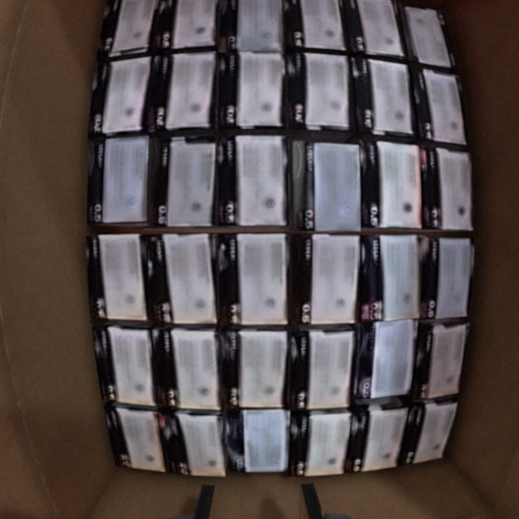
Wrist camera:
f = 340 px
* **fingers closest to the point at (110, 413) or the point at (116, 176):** point at (110, 413)
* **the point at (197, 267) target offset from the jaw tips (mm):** left 32, up 120, forward 26
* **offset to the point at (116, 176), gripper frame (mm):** left 80, up 170, forward 16
